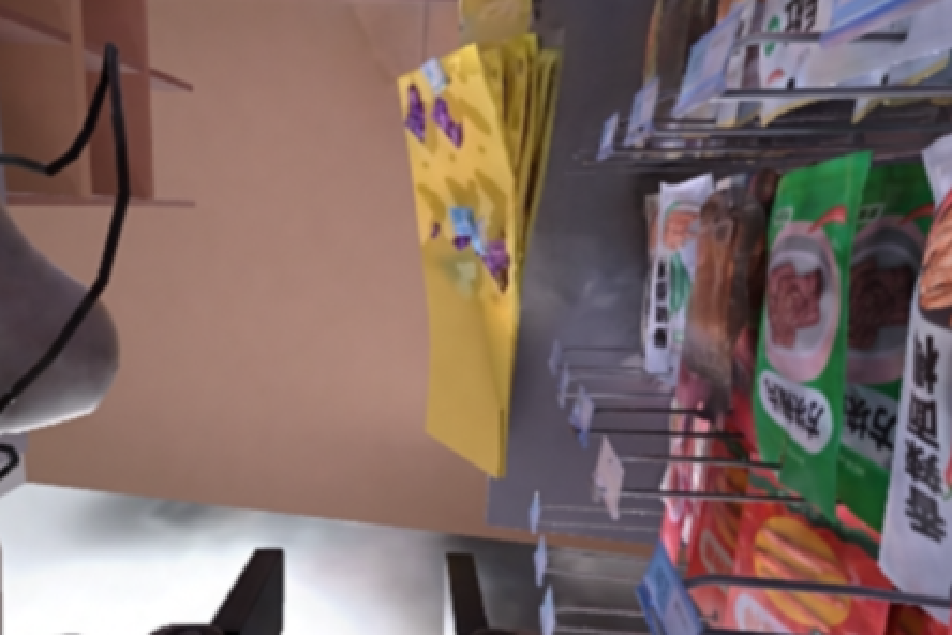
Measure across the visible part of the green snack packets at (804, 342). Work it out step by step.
True size ≈ 25.4 cm
Edges: (790, 491), (823, 163)
Apparent size = √((823 − 790)² + (491 − 163)²) = 330 px
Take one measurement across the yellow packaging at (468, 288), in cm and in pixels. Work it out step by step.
True size ≈ 72.7 cm
Edges: (450, 53), (483, 469)
Apparent size = √((483 − 450)² + (469 − 53)²) = 417 px
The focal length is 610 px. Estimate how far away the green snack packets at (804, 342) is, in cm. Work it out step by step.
Distance = focal length × true size ÷ apparent size = 610 × 25.4 ÷ 330 = 47.0 cm
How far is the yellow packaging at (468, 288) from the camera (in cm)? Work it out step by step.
Distance = focal length × true size ÷ apparent size = 610 × 72.7 ÷ 417 = 106.3 cm
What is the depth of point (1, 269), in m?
0.366
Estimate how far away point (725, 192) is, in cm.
64.0
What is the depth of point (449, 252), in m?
1.159
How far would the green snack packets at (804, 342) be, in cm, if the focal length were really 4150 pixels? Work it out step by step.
Distance = focal length × true size ÷ apparent size = 4150 × 25.4 ÷ 330 = 319.4 cm
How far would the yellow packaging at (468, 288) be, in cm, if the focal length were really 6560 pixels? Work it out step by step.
Distance = focal length × true size ÷ apparent size = 6560 × 72.7 ÷ 417 = 1143.7 cm
